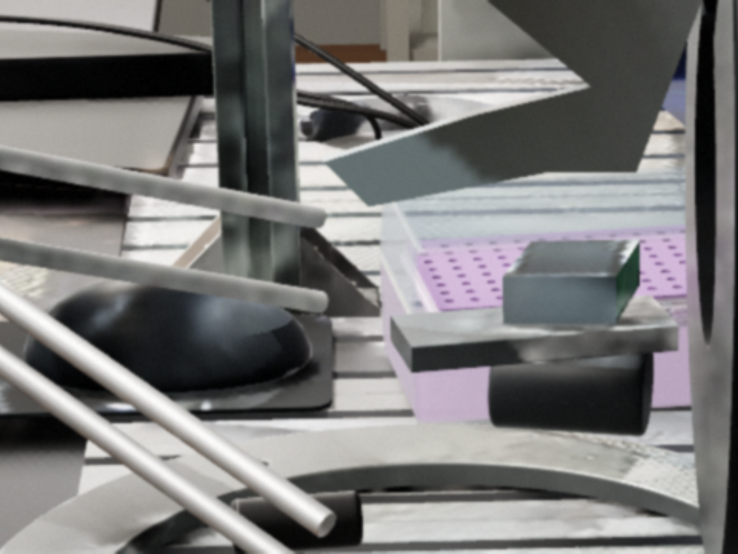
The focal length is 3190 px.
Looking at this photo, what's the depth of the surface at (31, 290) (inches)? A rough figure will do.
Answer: ~51 in
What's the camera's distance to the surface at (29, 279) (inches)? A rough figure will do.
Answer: ~52 in
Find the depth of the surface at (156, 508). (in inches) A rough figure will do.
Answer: ~40 in
